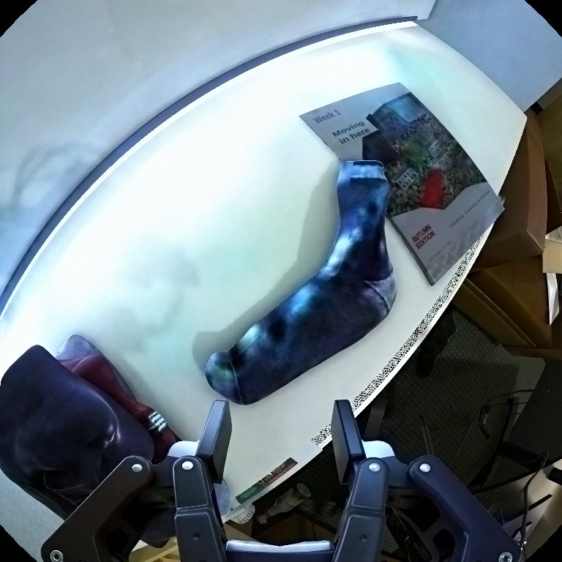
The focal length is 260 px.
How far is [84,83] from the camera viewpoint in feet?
0.450

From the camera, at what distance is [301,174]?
28.5cm

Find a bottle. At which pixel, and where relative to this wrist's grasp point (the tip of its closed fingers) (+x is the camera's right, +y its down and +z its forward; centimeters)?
(297,495), offset (7.2, 87.3, 73.0)

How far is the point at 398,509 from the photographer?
63 mm

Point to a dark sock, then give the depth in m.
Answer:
(275, 346), 0.237 m

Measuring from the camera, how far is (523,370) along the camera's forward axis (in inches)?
40.38

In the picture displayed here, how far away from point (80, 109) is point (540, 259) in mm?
1283

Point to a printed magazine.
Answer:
(450,200)

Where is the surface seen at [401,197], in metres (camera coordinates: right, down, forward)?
(0.149, -0.104, 0.282)

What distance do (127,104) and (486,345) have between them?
1624 millimetres

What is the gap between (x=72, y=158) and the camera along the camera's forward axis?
0.195 m

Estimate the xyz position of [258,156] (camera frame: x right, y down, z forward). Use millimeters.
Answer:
(-27, -151, 287)

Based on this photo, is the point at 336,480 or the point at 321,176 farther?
the point at 336,480

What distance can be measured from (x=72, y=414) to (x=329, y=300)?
0.771 feet

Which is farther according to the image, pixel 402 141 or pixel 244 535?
pixel 244 535

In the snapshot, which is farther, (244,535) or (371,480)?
(244,535)

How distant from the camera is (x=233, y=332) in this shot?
259mm

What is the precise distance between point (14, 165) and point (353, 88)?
1.493 feet

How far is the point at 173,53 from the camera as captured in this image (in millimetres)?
180

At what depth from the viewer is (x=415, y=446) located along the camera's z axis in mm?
962
